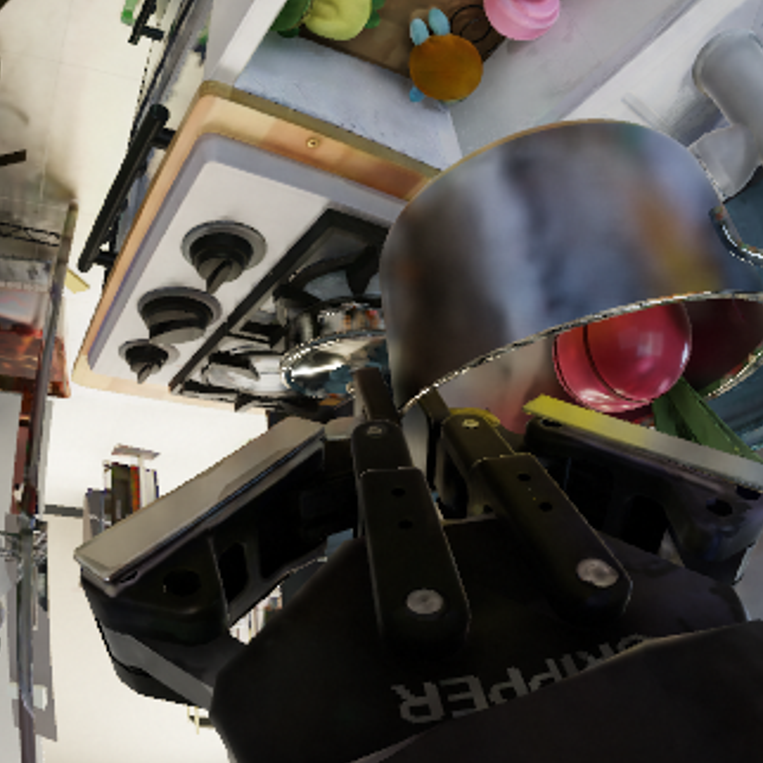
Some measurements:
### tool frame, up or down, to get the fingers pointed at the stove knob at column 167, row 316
down

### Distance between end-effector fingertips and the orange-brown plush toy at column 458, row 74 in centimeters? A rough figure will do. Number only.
22

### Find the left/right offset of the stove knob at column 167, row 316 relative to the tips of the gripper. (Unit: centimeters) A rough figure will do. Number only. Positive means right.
-11

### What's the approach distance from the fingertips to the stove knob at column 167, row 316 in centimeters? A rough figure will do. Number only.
20

